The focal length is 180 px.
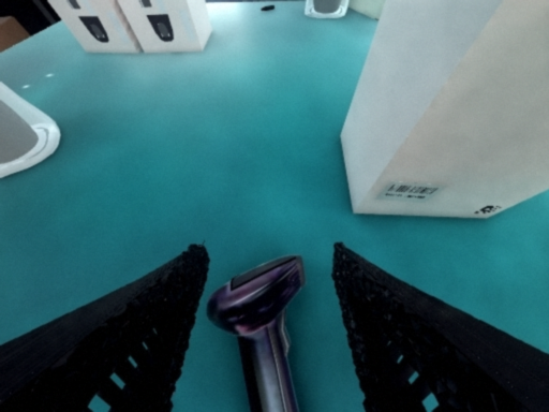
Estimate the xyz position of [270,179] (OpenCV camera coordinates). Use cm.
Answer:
(-0.6, -3.9, 27.1)

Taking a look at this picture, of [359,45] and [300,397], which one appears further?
[359,45]

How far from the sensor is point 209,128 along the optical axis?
0.34 meters

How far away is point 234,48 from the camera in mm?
506

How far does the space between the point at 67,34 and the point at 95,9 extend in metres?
0.32

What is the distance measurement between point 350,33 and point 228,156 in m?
0.56

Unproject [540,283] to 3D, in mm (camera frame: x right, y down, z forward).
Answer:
(278, 81, 190)

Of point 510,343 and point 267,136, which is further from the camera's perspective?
point 267,136

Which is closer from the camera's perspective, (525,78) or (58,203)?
(525,78)

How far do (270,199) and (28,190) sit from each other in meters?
0.37

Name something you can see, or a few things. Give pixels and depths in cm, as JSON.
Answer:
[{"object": "white barcode label", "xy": [412, 189], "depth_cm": 18.5}, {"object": "barcode scanner", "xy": [268, 342], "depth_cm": 14.1}]

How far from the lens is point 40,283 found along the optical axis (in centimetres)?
20.8

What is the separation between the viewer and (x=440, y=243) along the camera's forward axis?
0.706 ft

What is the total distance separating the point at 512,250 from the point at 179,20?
76.0 cm

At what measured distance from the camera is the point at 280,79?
16.28 inches

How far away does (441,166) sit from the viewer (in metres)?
0.16

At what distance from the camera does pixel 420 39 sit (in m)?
0.12

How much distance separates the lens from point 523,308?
0.590ft
